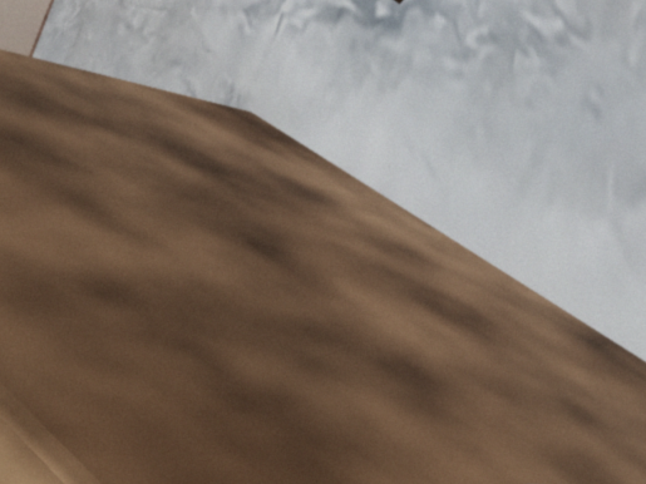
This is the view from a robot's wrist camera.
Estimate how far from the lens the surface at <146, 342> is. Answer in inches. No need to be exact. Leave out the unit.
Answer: 8
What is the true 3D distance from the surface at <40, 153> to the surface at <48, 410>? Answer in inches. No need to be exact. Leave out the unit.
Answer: 5
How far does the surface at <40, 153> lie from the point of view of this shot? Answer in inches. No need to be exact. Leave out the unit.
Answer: 12
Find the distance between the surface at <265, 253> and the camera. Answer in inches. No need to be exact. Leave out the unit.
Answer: 12
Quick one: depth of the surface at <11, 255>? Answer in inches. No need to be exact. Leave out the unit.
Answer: 9
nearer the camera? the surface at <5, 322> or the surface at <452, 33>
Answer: surface at <5, 322>
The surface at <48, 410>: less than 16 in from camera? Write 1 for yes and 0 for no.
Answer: 1
